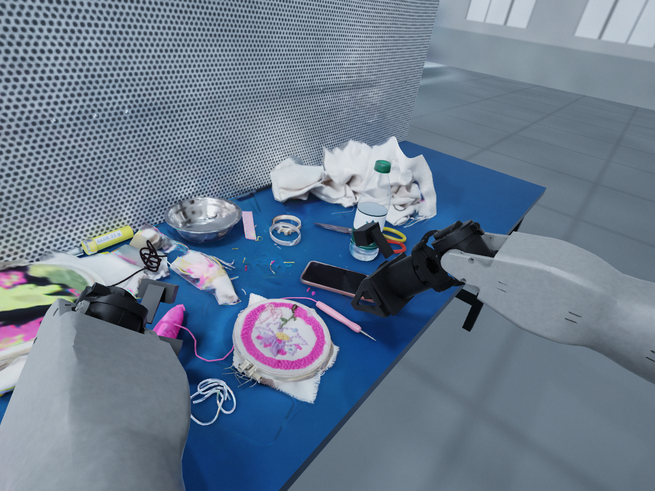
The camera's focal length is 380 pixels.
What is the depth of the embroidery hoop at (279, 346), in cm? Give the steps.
Actual span ≈ 17.1 cm
Endpoints: (232, 335), (335, 361)
Apparent span = √((335 − 232)² + (361 − 335)²) = 106 px
Depth = focal length × actual span / apparent span = 380 × 17.1 / 106 = 61.3 cm
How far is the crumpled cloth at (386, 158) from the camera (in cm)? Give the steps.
Actual span ≈ 30.4 cm
Endpoints: (322, 150), (427, 164)
Apparent span = √((427 − 322)² + (164 − 150)²) = 106 px
Depth = focal length × actual span / apparent span = 380 × 30.4 / 106 = 109.0 cm
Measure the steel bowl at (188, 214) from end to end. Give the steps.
Actual span ≈ 15.6 cm
Endpoints: (165, 219), (239, 219)
Apparent span = 239 − 165 = 74 px
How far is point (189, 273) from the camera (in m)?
0.73
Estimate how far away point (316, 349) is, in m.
0.62
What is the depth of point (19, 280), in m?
0.63
